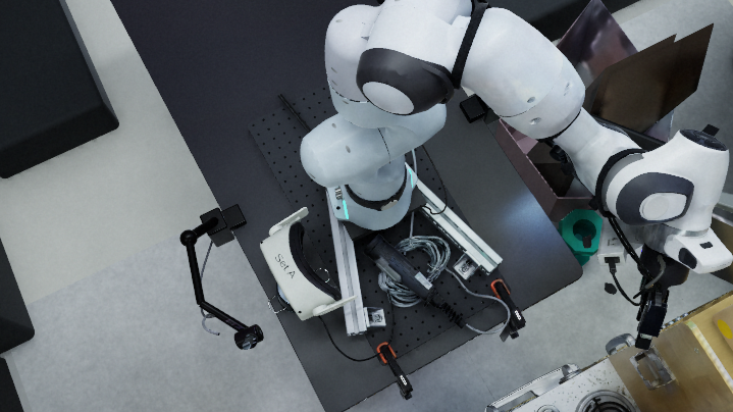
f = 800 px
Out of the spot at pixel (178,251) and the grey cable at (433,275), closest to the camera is the grey cable at (433,275).
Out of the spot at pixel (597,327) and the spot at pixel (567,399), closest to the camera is the spot at pixel (567,399).
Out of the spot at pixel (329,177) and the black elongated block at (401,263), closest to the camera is the spot at pixel (329,177).
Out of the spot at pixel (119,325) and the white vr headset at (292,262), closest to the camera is the white vr headset at (292,262).
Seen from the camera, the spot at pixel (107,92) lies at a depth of 2.59 m.
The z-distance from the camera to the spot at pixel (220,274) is 2.39 m.
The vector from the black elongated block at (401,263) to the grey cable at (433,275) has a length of 0.07 m.
